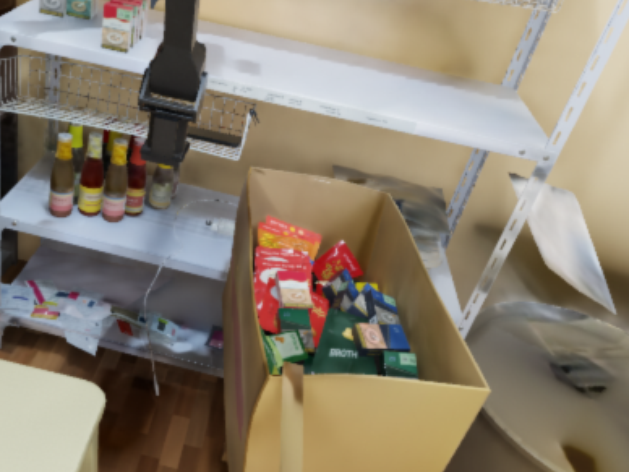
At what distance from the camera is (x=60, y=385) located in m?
1.133

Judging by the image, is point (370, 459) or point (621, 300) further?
point (621, 300)

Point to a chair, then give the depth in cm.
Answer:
[10, 441], 101.5 cm

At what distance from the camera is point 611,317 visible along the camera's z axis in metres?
2.061

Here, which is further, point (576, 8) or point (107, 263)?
point (107, 263)

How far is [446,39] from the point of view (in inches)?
64.56

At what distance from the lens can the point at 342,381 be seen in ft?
2.846

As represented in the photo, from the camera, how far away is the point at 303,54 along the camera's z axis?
1.531 metres

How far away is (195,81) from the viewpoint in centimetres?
87.2

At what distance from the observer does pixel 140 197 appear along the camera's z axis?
1592mm

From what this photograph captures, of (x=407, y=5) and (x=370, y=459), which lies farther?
(x=407, y=5)

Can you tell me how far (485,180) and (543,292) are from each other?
0.424 m

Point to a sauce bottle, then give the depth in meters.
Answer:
(111, 192), 1.516 meters

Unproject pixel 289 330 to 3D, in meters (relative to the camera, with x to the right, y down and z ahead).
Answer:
(-0.048, 0.164, 1.126)

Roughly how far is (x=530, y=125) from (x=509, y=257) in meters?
0.598

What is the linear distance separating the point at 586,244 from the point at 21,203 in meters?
1.302

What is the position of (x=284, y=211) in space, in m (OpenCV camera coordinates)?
(-0.069, -0.051, 1.366)

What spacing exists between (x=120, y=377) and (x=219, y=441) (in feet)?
1.094

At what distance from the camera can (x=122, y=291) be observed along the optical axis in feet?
5.841
